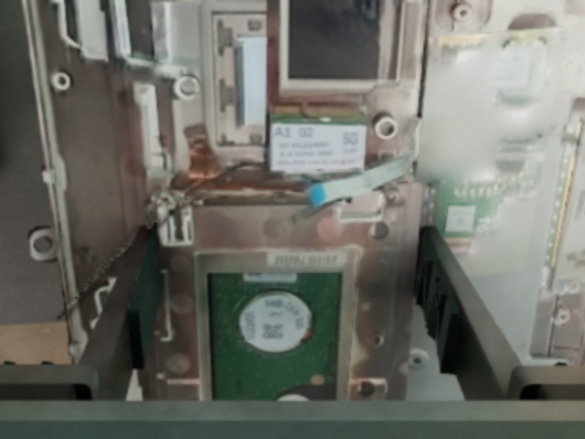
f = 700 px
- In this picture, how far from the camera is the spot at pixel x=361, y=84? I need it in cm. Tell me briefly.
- Roughly 20.7 cm from the viewpoint.
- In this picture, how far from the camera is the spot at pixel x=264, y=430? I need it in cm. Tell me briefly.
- Roughly 12.3 cm from the viewpoint.
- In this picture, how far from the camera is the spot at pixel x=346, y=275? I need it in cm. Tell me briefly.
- Roughly 22.4 cm from the viewpoint.
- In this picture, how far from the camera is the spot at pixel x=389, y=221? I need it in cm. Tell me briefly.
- Roughly 21.4 cm from the viewpoint.
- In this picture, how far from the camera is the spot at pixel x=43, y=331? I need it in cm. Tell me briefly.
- Roughly 119.6 cm from the viewpoint.
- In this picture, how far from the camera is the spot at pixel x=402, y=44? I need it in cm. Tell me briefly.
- Roughly 20.3 cm from the viewpoint.
